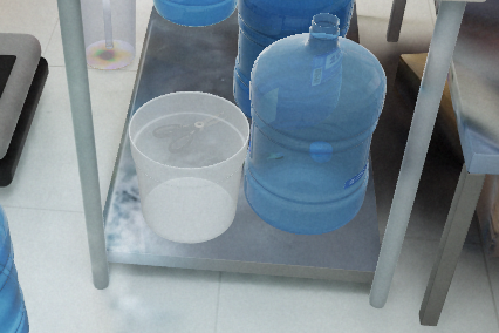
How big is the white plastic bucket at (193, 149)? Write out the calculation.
True span ≈ 33.2 cm
Edges: (189, 91), (189, 243)
Span in the image = 243 − 91 = 152 px
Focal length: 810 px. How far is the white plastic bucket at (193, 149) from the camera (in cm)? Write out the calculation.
Distance from the camera = focal length × true span ÷ span in the image = 810 × 33.2 ÷ 152 = 176.9 cm
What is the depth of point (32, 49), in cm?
217.2
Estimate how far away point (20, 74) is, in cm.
208.3
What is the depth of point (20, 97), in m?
2.042
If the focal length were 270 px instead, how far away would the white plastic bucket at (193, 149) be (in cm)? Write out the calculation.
Distance from the camera = focal length × true span ÷ span in the image = 270 × 33.2 ÷ 152 = 59.0 cm
